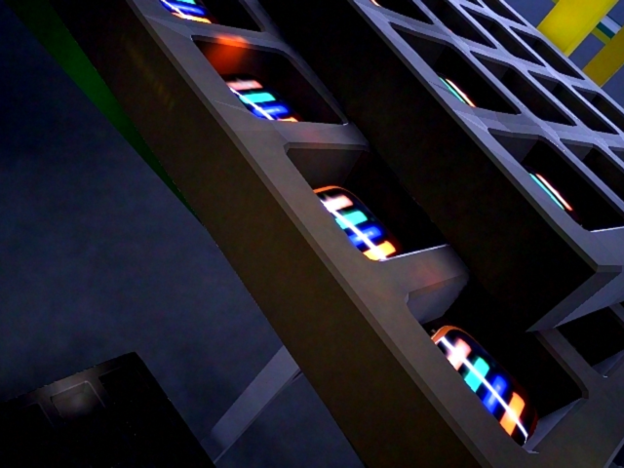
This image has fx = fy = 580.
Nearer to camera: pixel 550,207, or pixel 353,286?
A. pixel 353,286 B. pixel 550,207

A. pixel 353,286

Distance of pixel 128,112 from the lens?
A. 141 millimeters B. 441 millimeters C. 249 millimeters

C. 249 millimeters

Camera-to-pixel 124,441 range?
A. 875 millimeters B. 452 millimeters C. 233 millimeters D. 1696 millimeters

A. 875 millimeters

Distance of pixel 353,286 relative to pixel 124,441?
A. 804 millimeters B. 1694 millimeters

A. 804 millimeters

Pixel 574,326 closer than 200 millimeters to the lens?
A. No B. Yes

A. No

